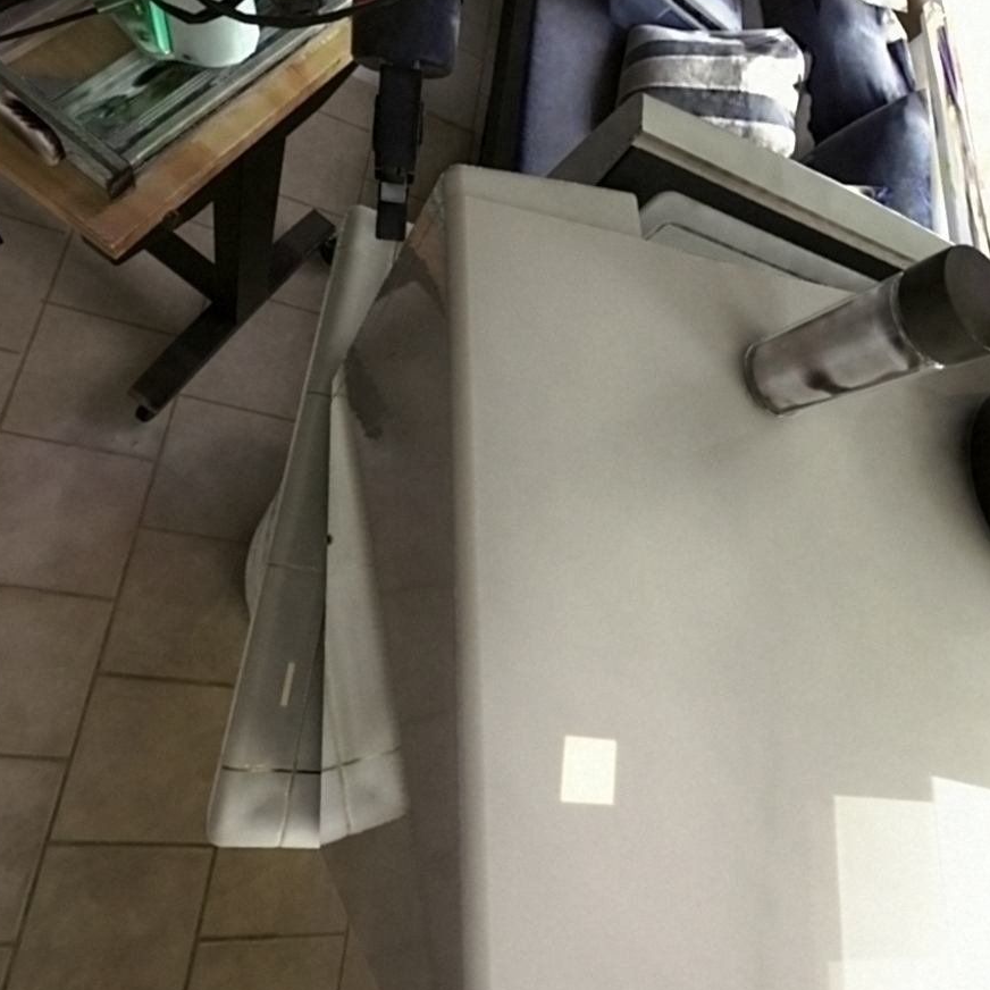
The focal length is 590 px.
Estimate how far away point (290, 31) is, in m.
0.799
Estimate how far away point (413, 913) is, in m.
0.238
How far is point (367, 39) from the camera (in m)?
0.389
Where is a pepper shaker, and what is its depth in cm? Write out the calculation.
Location: (839, 343)
Endpoints: (754, 398), (906, 328)
Size in pixels = sqrt((906 - 754)**2 + (398 - 328)**2) = 167 px
Physical size ~ 7.0 cm
Distance from the camera = focal length * physical size / size in pixels = 590 * 7.0 / 167 = 24.7 cm
